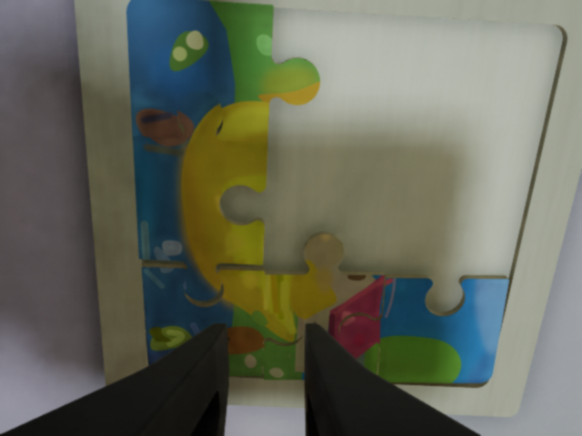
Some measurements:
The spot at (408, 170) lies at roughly 11.9 cm from the camera.
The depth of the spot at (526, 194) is 12.2 cm.
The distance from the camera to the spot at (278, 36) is 10.9 cm.
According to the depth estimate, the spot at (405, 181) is 12.0 cm from the camera.
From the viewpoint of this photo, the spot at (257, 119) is 11.3 cm away.
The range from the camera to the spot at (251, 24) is 10.6 cm.
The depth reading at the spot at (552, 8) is 10.6 cm.
